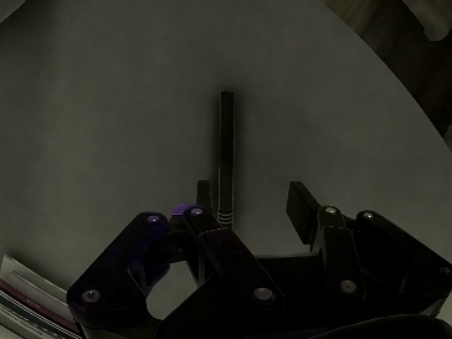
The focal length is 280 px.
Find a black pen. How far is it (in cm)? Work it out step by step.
Position in the image: (229, 132)
Edges: (225, 212), (227, 90)
Size in pixels = sqrt((227 - 225)^2 + (212 - 90)^2) = 122 px
True size ≈ 8.3 cm
Distance from the camera = focal length * true size / size in pixels = 280 * 8.3 / 122 = 19.0 cm
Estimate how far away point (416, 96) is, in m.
1.001
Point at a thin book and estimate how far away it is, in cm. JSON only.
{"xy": [3, 313], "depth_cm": 19.9}
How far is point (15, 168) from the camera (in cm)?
19.2
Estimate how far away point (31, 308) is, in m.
0.212
